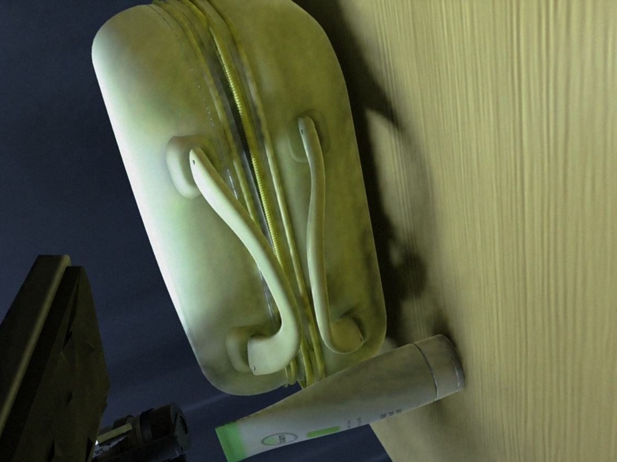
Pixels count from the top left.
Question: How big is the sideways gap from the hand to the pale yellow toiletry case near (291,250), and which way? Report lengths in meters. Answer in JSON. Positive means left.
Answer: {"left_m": 0.006}

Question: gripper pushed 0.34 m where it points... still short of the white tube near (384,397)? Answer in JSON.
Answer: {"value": false}

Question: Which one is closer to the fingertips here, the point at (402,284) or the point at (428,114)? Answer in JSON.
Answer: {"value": "point at (428,114)"}

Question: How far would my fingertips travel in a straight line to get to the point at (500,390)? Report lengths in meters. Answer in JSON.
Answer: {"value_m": 0.294}

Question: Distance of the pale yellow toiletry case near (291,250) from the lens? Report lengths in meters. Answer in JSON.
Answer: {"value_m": 0.432}

